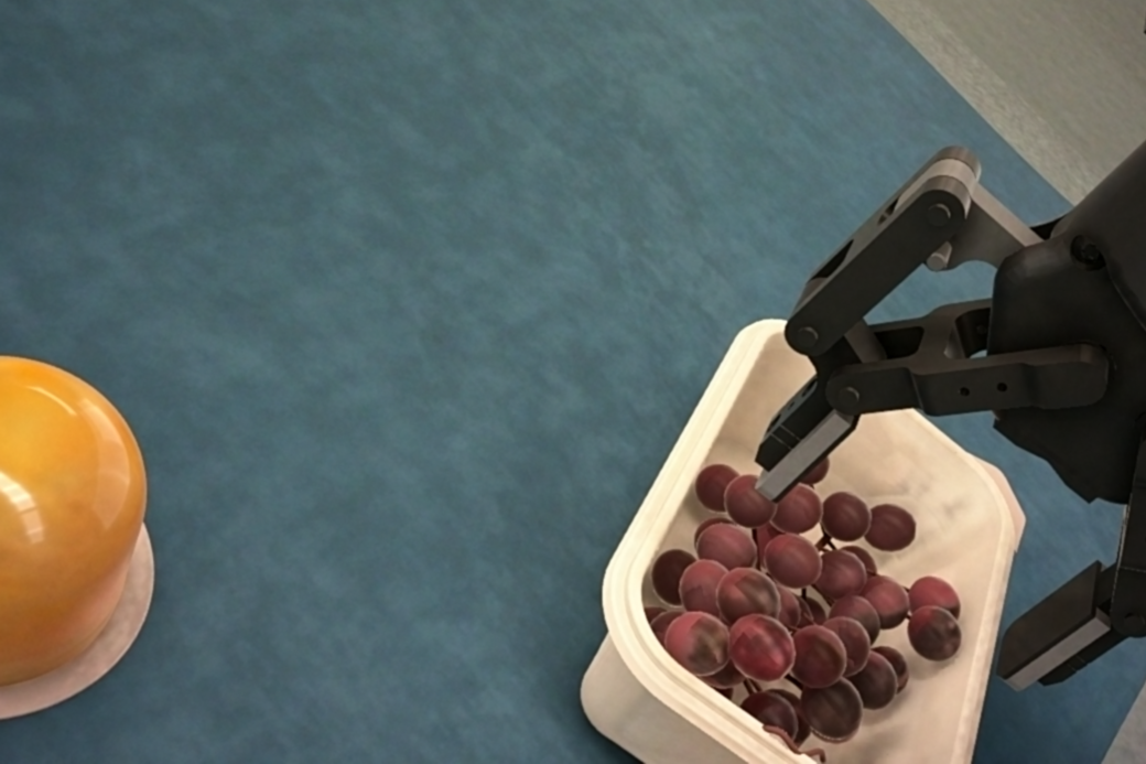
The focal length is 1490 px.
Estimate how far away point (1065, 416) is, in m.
0.353
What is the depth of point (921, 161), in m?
0.823
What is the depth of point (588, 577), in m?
0.489
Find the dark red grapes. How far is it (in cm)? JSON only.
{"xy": [839, 682], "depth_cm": 43.1}
